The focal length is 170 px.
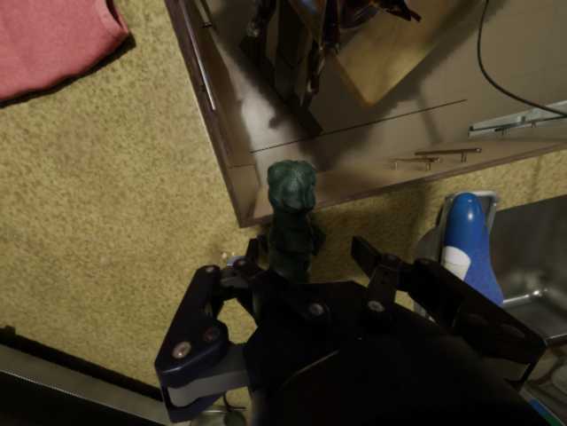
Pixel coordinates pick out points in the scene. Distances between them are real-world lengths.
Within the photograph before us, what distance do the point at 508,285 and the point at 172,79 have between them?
101.3 cm

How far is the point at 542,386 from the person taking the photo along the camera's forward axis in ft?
1.513

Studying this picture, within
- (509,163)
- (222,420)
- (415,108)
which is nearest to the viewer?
(509,163)

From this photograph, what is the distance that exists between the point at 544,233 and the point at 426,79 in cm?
97.1

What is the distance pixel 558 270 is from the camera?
1.676ft

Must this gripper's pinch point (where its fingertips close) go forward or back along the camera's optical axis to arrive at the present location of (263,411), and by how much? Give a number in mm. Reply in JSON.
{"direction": "back", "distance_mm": 131}

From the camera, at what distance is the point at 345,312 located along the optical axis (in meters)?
0.077

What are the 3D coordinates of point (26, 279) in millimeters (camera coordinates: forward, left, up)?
(284, 422, -108)

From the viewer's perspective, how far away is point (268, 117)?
1008 millimetres

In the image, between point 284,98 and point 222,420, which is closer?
point 222,420

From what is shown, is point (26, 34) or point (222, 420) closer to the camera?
point (26, 34)

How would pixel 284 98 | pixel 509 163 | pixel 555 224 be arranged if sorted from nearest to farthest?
pixel 509 163, pixel 555 224, pixel 284 98

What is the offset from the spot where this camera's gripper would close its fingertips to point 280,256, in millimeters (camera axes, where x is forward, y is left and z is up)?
(69, 24, -34)

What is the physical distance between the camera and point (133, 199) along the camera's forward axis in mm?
259

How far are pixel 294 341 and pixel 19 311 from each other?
20.92 inches

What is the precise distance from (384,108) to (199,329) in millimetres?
1332

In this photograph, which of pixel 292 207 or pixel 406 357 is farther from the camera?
pixel 292 207

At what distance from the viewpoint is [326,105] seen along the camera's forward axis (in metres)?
1.008

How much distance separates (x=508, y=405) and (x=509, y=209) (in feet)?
2.423

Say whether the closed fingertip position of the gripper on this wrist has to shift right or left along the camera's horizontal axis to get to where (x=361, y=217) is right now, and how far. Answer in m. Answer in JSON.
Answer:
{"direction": "right", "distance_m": 0.110}

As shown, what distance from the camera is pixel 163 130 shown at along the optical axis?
23.5 cm

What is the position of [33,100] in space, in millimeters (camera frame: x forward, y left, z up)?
(217, 313, 140)

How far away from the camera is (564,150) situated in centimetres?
27.9

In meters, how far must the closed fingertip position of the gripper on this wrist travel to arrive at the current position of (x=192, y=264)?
0.222

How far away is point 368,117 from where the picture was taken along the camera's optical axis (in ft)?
3.416

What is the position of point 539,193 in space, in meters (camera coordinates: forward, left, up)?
(0.298, -0.440, 0.034)

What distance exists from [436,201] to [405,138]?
3.437ft
